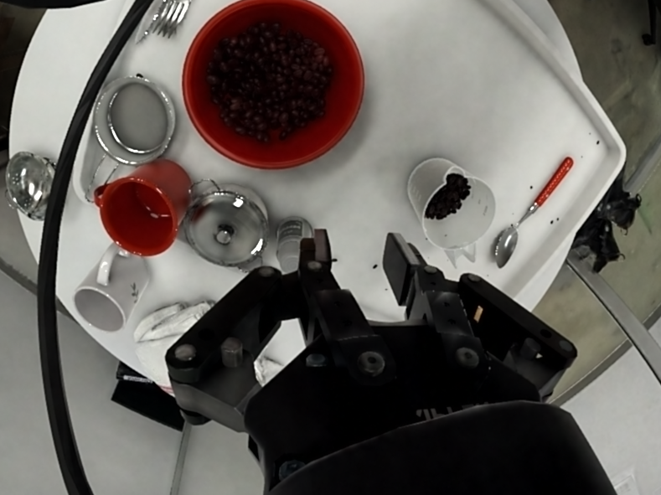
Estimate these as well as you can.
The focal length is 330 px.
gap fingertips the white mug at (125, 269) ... 34.2 cm
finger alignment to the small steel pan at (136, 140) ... Left 21.9 cm, up 3.8 cm
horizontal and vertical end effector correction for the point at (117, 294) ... Left 25.4 cm, down 13.5 cm
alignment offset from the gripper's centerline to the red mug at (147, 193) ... Left 21.8 cm, down 2.9 cm
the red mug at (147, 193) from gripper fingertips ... 30.4 cm
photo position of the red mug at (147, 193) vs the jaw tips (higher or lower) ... Higher
